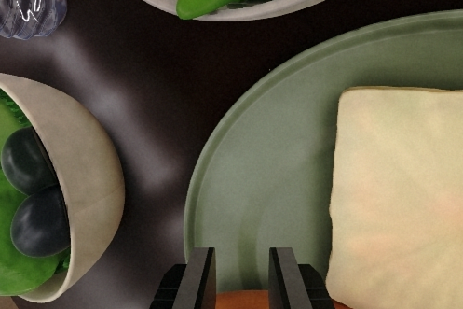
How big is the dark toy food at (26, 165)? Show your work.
Real span ~ 3.4 cm
Opposite edges: (12, 132), (38, 191)
Span in pixels = sqrt((38 - 12)**2 + (191 - 132)**2) = 64 px
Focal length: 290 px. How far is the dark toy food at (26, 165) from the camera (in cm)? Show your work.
Distance from the camera = focal length * real span / span in pixels = 290 * 3.4 / 64 = 15.4 cm
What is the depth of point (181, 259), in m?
0.23
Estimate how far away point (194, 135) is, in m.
0.20
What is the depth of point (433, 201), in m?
0.12
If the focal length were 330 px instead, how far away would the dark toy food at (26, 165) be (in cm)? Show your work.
Distance from the camera = focal length * real span / span in pixels = 330 * 3.4 / 64 = 17.5 cm
